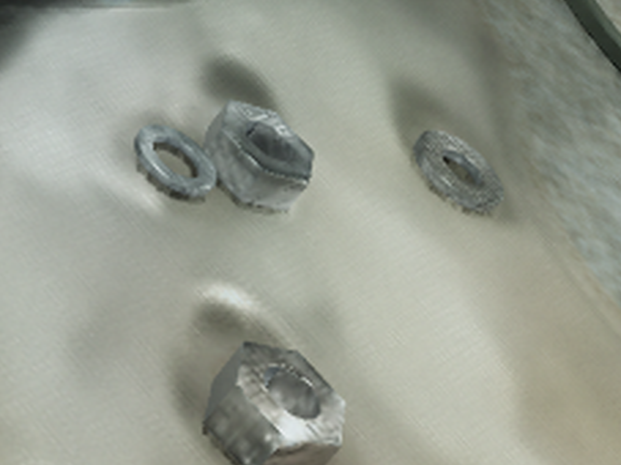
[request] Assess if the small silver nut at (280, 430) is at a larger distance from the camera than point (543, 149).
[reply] No.
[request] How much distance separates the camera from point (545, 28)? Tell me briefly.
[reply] About 14.7 inches.
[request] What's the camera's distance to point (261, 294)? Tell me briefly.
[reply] About 9.9 inches.
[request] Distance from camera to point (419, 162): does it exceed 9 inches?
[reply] Yes.
